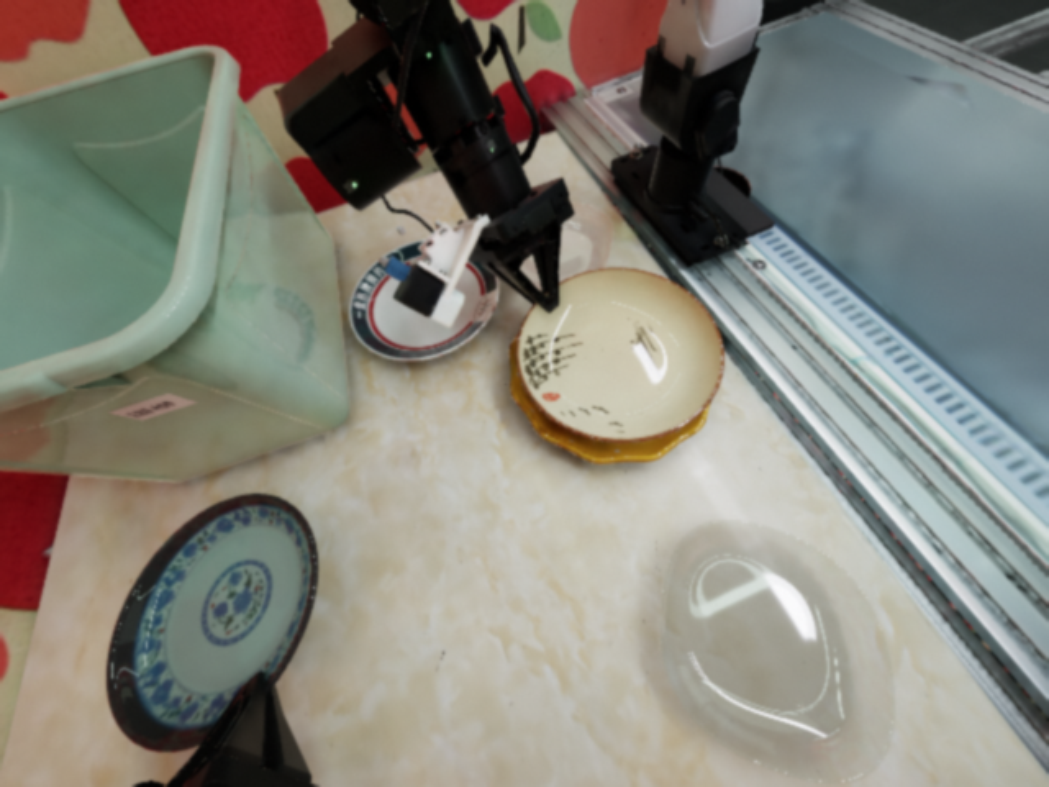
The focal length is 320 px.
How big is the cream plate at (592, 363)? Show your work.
Real size ≈ 17.8 cm
Edge pixels: (516, 354), (724, 354)
Size in the image = 724 - 516 = 208 px
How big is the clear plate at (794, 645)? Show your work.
Real size ≈ 14.4 cm
Edge pixels: (660, 652), (887, 652)
Size in the image = 887 - 660 = 227 px
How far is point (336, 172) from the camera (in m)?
0.216
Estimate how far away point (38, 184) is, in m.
0.322
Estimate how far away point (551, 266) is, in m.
0.296
